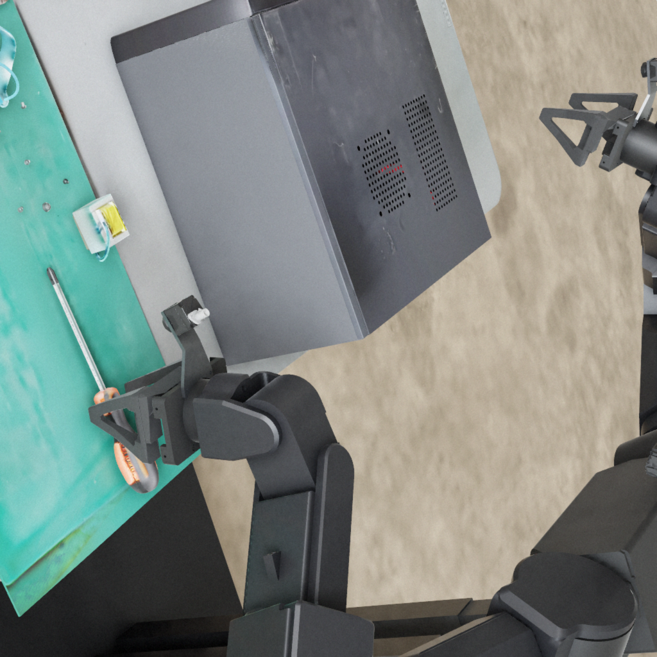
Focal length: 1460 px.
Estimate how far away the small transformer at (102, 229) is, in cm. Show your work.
Real size: about 4.6 cm
Opposite edges: (89, 202), (110, 246)
Apparent size = sqrt((110 - 89)^2 + (246 - 202)^2) = 49 px
Distance = focal length * real size / apparent size = 1460 * 4.6 / 49 = 137.1 cm
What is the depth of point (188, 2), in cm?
159.2
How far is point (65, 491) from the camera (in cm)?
130.0
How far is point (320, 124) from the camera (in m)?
1.444
